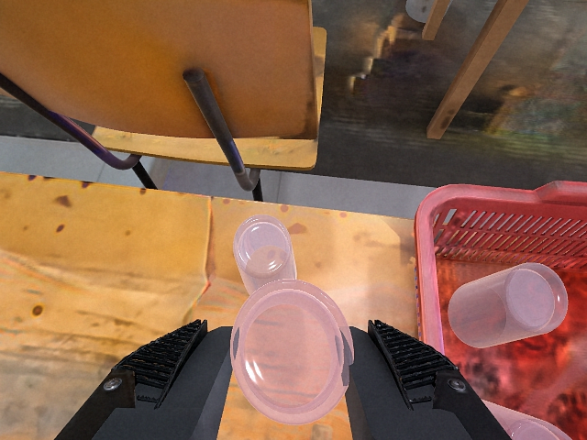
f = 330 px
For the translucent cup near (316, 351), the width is 4.8 cm.
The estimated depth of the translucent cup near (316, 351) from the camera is 13.0 cm.
